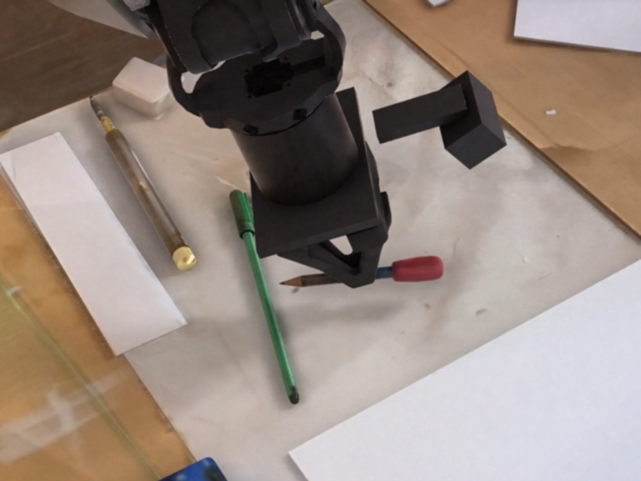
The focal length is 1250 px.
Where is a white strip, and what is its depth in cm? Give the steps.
Position in the image: (56, 179)
Endpoints: (58, 260), (120, 223)
Apparent size = sqrt((120 - 58)^2 + (260 - 223)^2) = 72 px
Physical size: about 4.7 cm
Depth = focal length * physical size / apparent size = 1250 * 4.7 / 72 = 81.6 cm
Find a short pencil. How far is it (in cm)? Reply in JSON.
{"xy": [315, 280], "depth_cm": 73.9}
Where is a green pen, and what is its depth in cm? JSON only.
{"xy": [282, 353], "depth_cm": 72.1}
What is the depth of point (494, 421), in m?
0.692
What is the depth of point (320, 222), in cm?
64.2
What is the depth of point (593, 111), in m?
0.863
